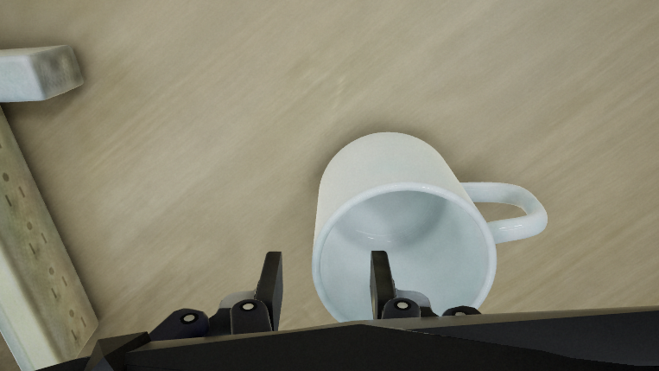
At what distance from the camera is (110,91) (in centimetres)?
27.4

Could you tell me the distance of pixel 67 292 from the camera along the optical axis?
0.298 m

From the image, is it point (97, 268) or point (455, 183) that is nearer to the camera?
point (455, 183)

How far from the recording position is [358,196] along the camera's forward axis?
0.651ft

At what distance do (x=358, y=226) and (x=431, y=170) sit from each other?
0.295 feet

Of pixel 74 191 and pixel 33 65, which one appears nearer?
pixel 33 65

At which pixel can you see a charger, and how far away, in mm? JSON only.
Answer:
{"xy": [15, 77], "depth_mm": 229}

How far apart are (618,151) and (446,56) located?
11.5 cm

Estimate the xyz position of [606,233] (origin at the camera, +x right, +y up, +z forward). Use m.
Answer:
(0.168, -0.029, 0.303)

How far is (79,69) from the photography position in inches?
10.52

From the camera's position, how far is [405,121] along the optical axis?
0.915 ft

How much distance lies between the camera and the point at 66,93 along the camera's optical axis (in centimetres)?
27.4

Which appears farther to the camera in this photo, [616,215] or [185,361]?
[616,215]

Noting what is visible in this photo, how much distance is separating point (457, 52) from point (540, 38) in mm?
43

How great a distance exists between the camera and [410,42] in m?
0.264

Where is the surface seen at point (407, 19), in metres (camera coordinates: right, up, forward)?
(0.040, 0.086, 0.259)

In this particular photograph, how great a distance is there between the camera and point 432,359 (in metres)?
0.029

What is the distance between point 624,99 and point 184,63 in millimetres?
240
